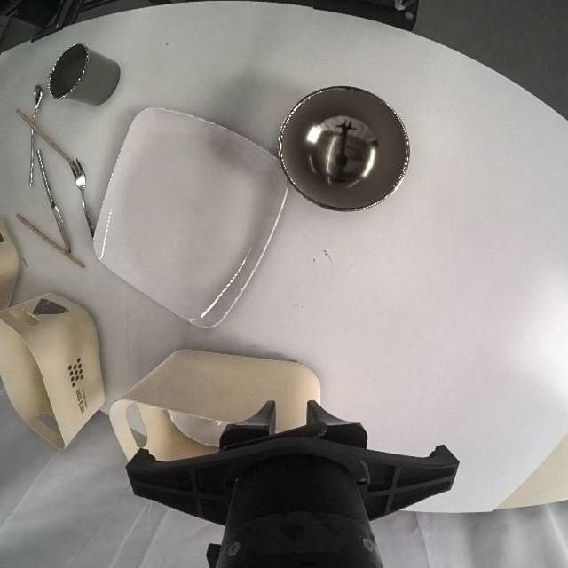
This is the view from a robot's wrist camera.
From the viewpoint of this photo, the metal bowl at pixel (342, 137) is 27.4 cm away.
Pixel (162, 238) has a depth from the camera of 34.7 cm.
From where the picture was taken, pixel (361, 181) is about 27.8 cm away.
